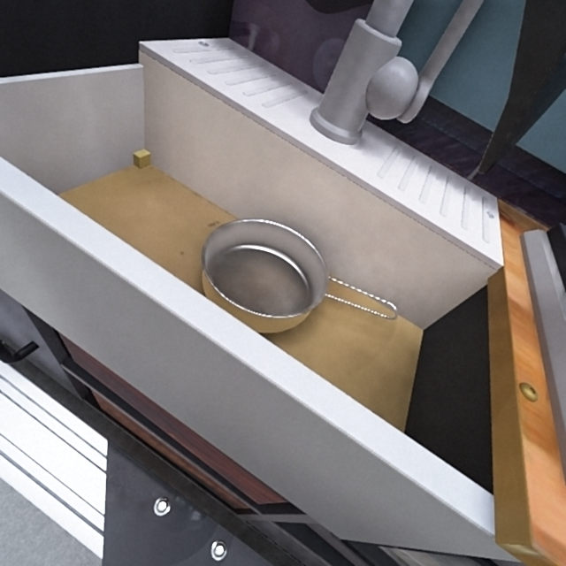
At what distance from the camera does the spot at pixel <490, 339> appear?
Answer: Roughly 178 millimetres
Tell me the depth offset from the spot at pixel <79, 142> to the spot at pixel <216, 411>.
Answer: Roughly -63 millimetres
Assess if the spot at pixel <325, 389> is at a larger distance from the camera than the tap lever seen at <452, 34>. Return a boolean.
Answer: False
